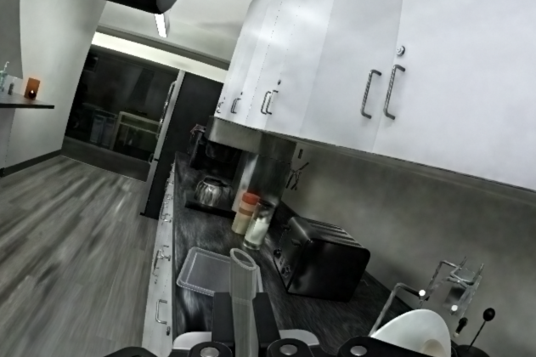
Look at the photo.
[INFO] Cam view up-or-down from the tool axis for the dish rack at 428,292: down
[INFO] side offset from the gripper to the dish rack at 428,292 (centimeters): right 14.2
